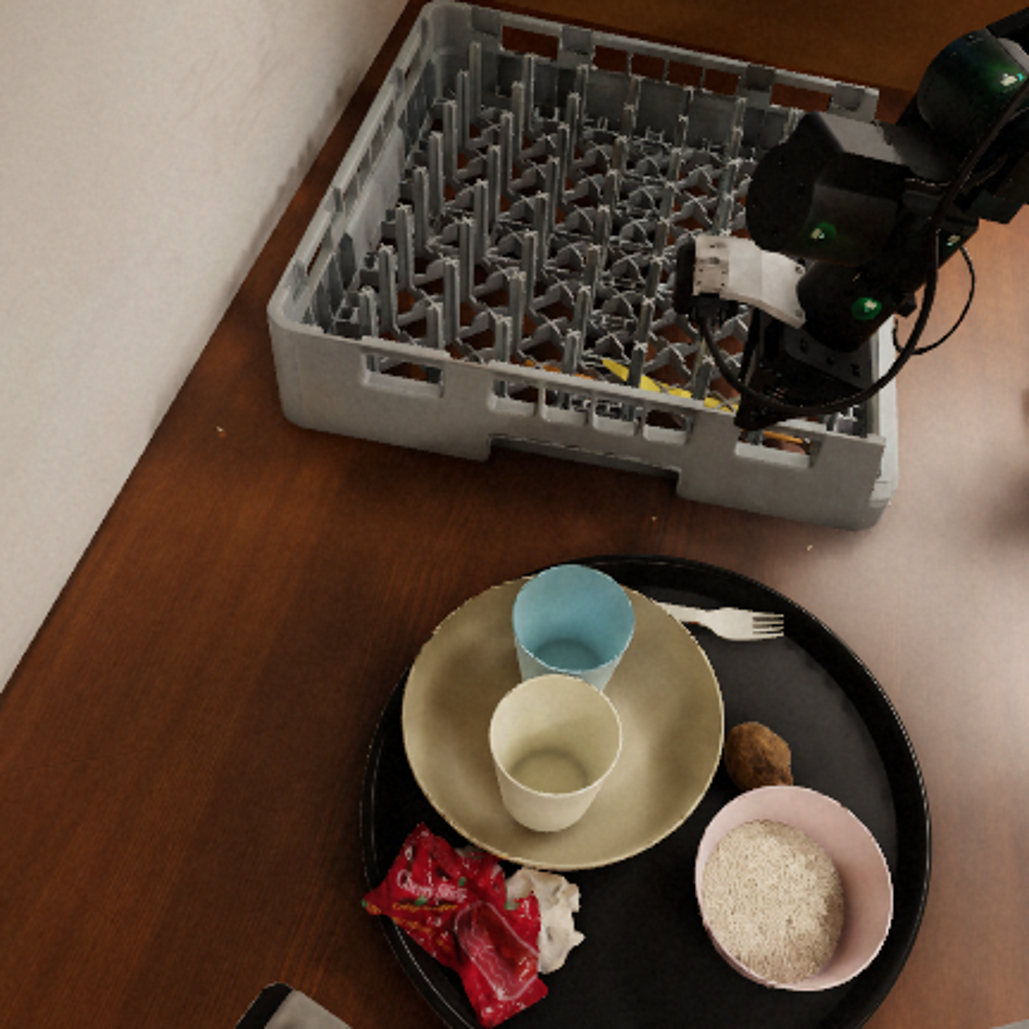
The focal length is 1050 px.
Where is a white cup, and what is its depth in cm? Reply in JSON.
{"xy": [560, 722], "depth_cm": 66.5}
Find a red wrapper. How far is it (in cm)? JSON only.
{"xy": [458, 894], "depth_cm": 60.4}
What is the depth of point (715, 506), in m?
0.846
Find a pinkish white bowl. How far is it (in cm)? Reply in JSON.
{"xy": [827, 815], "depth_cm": 66.1}
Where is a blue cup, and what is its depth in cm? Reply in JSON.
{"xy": [565, 608], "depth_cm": 70.9}
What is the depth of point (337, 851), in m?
0.640
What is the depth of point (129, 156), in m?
0.689
